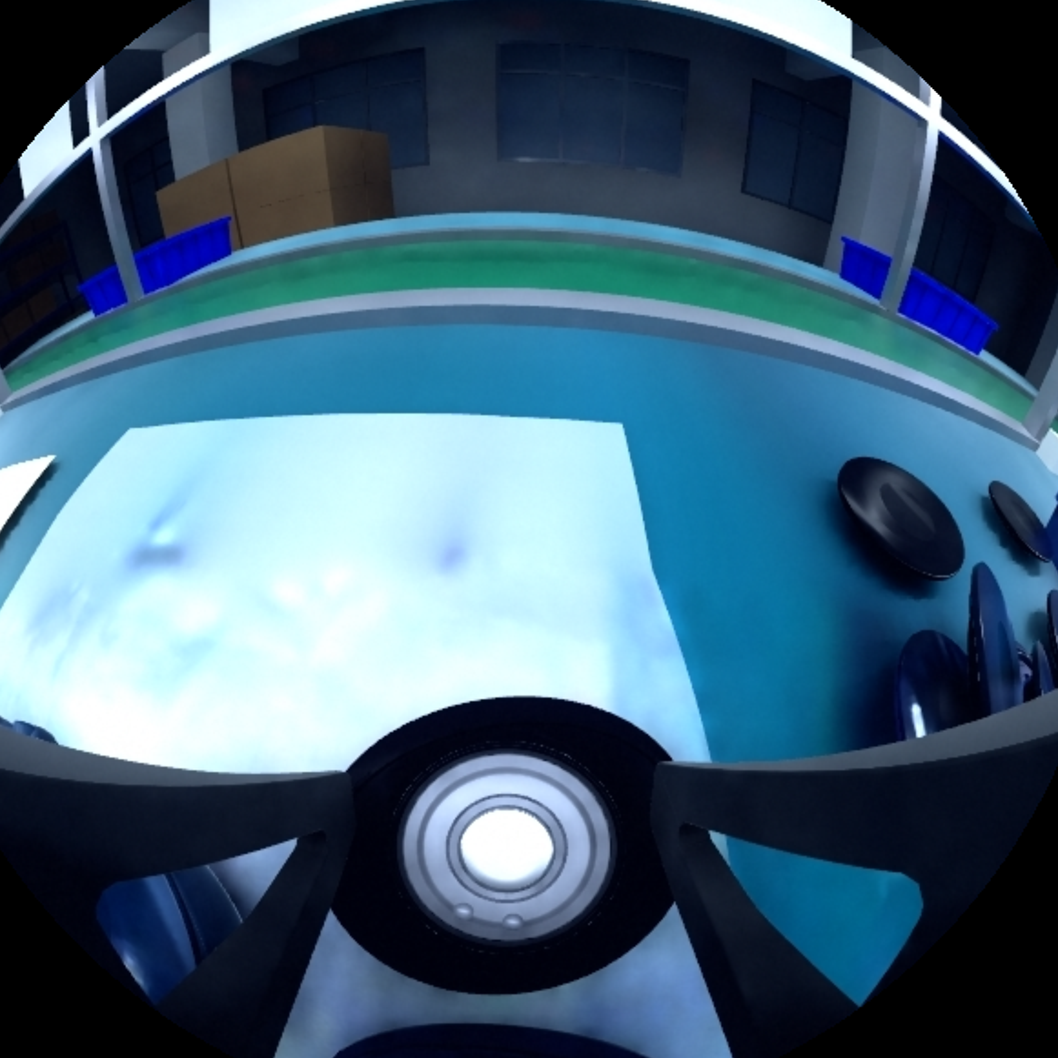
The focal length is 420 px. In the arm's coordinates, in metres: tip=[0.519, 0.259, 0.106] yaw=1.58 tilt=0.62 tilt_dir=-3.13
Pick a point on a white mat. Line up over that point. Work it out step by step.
White mat: at (275, 620)
Going straight down, the gripper lands at: (501, 811)
Error right in the picture ≈ -0.064 m
Error up in the picture ≈ 0.045 m
Picture right, in the arm's axes = (cos(yaw), sin(yaw)) = (cos(1.58), sin(1.58)) = (-0.009, 1.000)
Picture up, in the arm's axes = (-sin(yaw), cos(yaw)) = (-1.000, -0.009)
Move = error right × picture right + error up × picture up = -0.064 × (-0.009, 1.000) + 0.045 × (-1.000, -0.009) = (-0.044, -0.064) m
New position = tip + move = (0.519, 0.259) + (-0.044, -0.064) = (0.475, 0.195) m
Length of the move = √((-0.044)² + (-0.064)²) = 0.078 m
Lined up already (within 0.02 m)? 0.078 ≥ 0.02, so no
